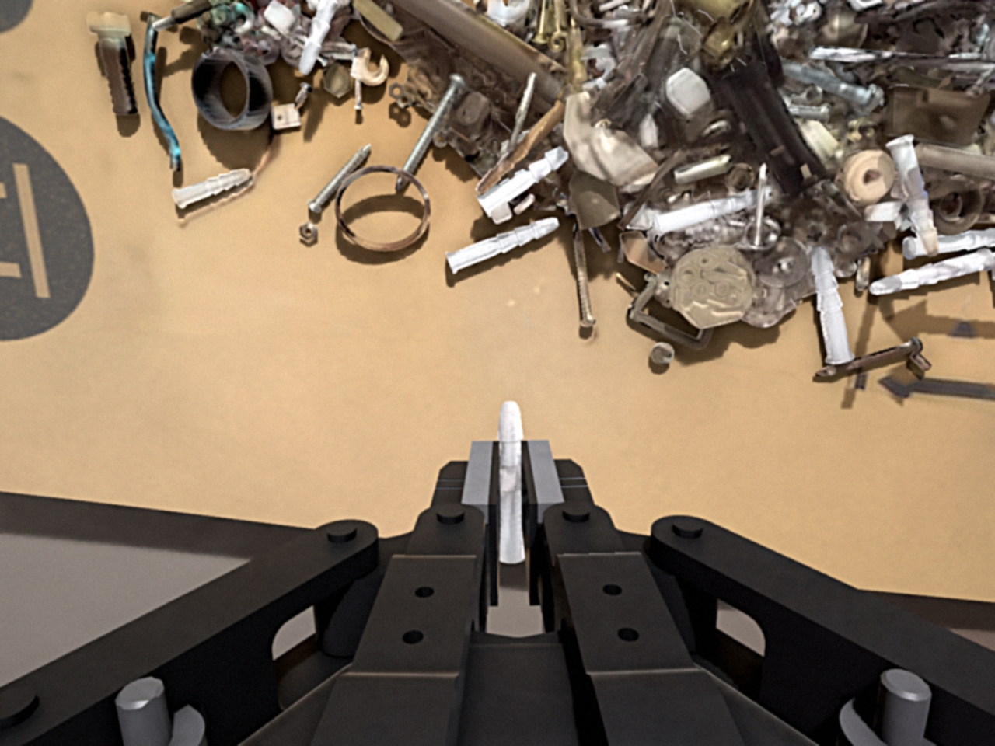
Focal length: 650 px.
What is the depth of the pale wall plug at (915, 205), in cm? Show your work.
Actual size ≈ 3.8 cm
Endpoints: (899, 138), (928, 256)
Size in the image = √((928 − 899)² + (256 − 138)²) = 122 px
Distance = focal length × actual size / size in the image = 650 × 3.8 / 122 = 20.2 cm
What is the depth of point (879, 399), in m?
0.237
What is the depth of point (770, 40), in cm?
18.7
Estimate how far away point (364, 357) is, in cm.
22.8
